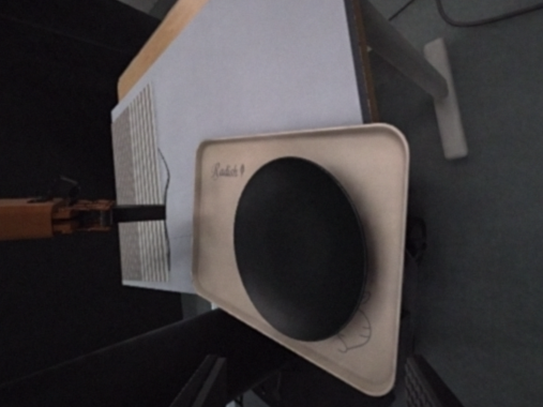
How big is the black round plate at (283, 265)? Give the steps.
Actual span ≈ 20.4 cm
Edges: (300, 157), (300, 340)
Span in pixels = 340 - 157 = 183 px
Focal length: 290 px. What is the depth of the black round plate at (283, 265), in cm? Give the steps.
Distance from the camera = focal length * actual span / span in pixels = 290 * 20.4 / 183 = 32.3 cm
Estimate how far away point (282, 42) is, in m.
0.371
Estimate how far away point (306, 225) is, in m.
0.327
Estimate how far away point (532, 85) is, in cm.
68.6
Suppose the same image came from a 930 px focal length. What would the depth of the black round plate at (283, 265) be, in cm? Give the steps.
Distance from the camera = focal length * actual span / span in pixels = 930 * 20.4 / 183 = 103.7 cm
